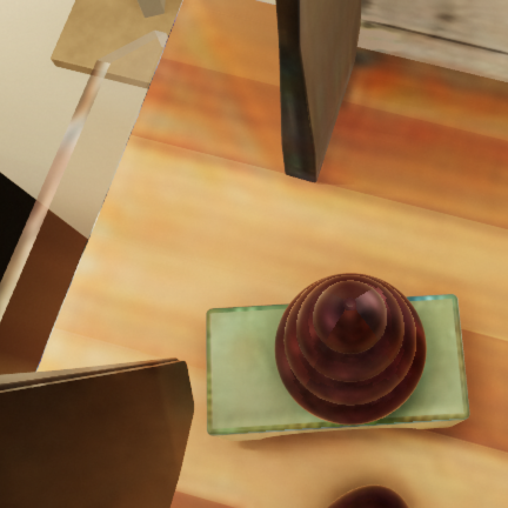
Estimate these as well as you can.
remaining stroke from the fingertips to the dark red ridged cone seen at column 341, row 348: 0.009m.
remaining stroke from the fingertips to the surface at column 343, row 479: 0.035m.
remaining stroke from the fingertips to the surface at column 453, row 209: 0.094m.
sideways move to the dark red ridged cone seen at column 341, row 348: 0.002m to the left.
the surface at column 343, row 479 sideways distance from gripper: 0.003m to the left.
fingertip-to-surface at column 453, row 209 lateral offset: 0.029m to the right.
